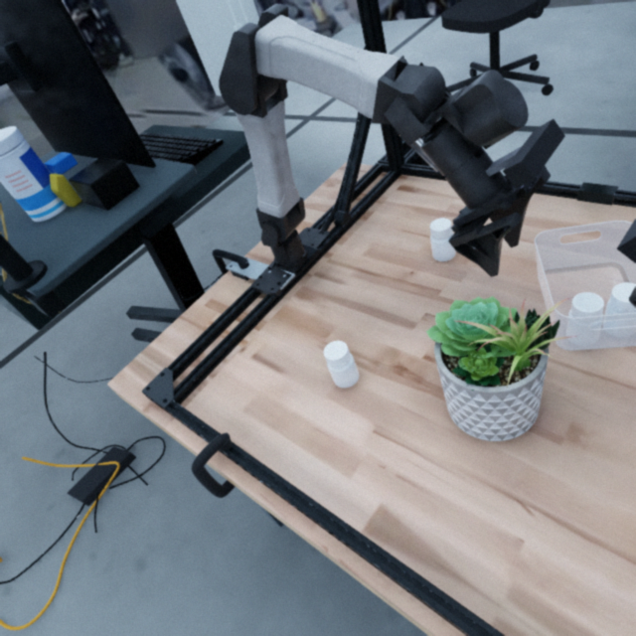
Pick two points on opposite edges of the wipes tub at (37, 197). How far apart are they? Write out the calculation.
Actual size ~ 10.0 cm
Edge pixels: (6, 188), (42, 162)
Size in pixels = sqrt((42 - 6)**2 + (188 - 162)**2) = 44 px
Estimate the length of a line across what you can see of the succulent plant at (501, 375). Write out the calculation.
Actual size ~ 17.5 cm
Edge pixels: (501, 307), (501, 440)
Size in pixels = 440 - 307 = 133 px
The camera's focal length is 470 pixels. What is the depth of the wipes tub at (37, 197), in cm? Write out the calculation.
Distance = focal length * actual size / size in pixels = 470 * 10.0 / 44 = 106.8 cm
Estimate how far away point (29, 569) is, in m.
1.544
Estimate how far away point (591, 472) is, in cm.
56.9
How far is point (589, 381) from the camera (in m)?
0.648
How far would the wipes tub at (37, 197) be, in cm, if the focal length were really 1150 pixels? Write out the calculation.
Distance = focal length * actual size / size in pixels = 1150 * 10.0 / 44 = 261.4 cm
